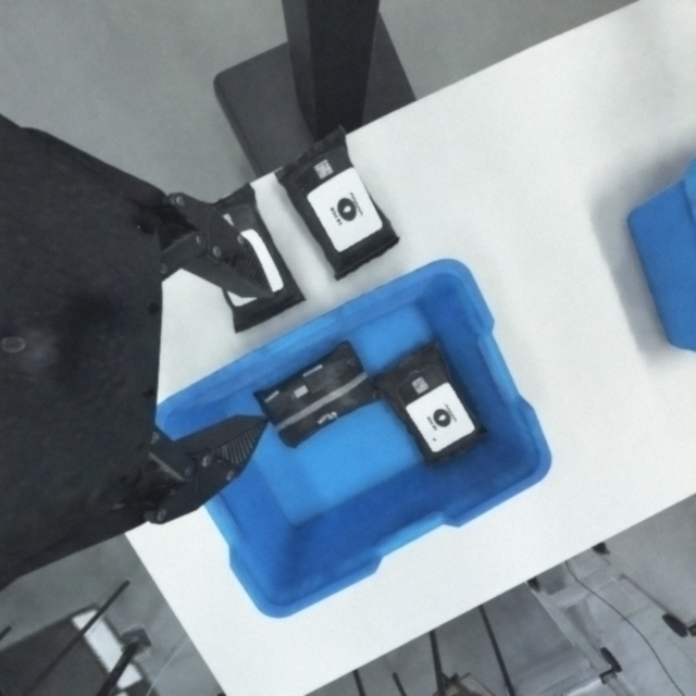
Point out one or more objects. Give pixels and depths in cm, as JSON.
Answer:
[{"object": "table", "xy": [608, 667], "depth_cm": 60.5}, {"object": "black packet", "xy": [310, 387], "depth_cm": 25.1}]

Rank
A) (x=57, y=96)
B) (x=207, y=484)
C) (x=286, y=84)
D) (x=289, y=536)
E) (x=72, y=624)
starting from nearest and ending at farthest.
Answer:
(x=207, y=484)
(x=289, y=536)
(x=286, y=84)
(x=57, y=96)
(x=72, y=624)

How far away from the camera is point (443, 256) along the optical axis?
288 millimetres

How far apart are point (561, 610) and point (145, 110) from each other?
2279mm

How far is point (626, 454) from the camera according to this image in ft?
1.057

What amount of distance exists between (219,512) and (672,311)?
0.557 metres

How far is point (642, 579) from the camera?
2.362 feet

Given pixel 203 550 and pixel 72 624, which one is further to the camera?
pixel 72 624

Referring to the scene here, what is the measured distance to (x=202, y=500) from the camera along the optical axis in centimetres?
10.7

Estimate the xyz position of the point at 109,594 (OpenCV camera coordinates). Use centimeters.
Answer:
(-107.0, 110.4, 106.4)

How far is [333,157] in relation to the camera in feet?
0.768

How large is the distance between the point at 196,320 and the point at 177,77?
4.322 ft

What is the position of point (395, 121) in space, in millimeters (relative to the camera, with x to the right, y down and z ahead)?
(54, -261, 273)

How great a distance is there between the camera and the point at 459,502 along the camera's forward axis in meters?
0.239

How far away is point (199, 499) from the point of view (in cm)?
10.5

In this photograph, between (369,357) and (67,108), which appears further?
(67,108)

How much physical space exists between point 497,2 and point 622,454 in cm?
173.0

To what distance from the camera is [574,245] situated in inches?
11.66
